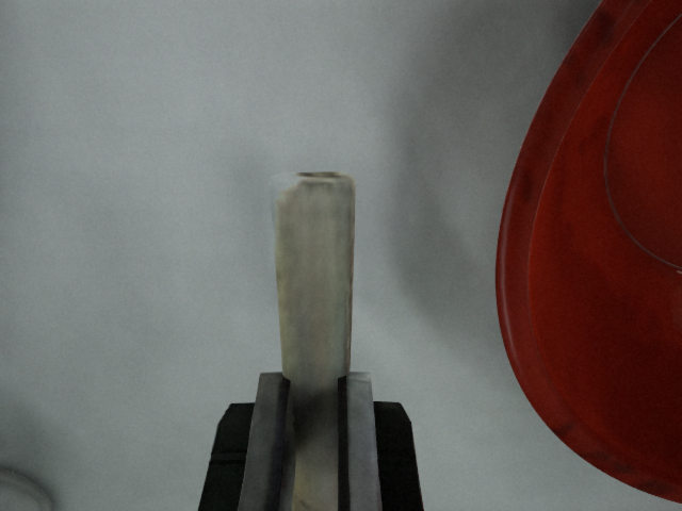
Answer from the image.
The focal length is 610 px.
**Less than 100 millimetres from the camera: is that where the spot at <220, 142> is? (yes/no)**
No

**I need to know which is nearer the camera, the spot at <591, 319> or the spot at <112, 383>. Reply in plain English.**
Going with the spot at <591, 319>.

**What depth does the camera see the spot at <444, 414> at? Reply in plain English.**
It's about 214 millimetres away.

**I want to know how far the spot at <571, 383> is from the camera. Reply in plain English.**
That's 141 millimetres.

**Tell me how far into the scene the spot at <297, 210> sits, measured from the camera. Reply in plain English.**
Its depth is about 96 millimetres.

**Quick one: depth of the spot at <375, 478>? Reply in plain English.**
That's 98 millimetres.

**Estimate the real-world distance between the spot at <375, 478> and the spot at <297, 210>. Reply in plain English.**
Looks like 45 millimetres.

